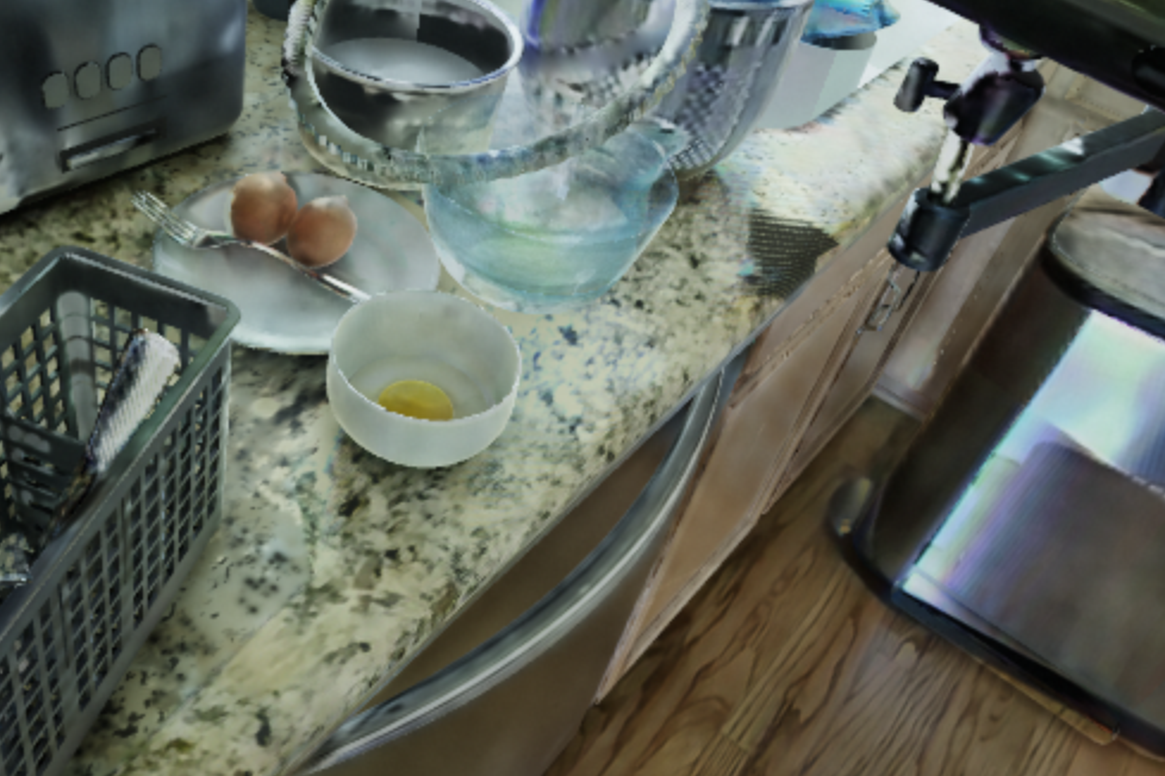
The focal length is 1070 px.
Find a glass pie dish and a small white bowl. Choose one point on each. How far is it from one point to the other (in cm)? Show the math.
Glass pie dish: pixel (551, 13), depth ≈ 67.6 cm
Small white bowl: pixel (408, 351), depth ≈ 65.5 cm
Gap in the image plane ≈ 23.1 cm
Depth gap = 67.6 − 65.5 = 2.1 cm
Distance = √(gap in the image plane² + depth gap²) = √(23.1² + 2.1²) = 23.2 cm
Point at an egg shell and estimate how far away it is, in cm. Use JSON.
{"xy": [246, 208], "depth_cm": 69.5}
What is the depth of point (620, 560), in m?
0.70
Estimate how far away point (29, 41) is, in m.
0.65
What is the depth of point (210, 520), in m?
0.54
